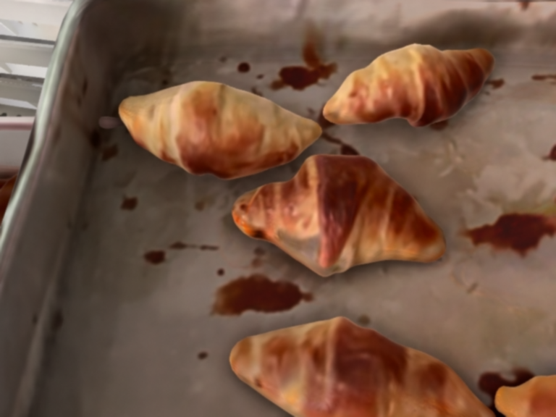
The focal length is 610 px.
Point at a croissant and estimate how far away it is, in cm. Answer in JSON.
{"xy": [237, 121], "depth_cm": 25.5}
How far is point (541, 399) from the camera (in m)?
0.220
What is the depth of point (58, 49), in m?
0.278
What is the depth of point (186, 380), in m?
0.255
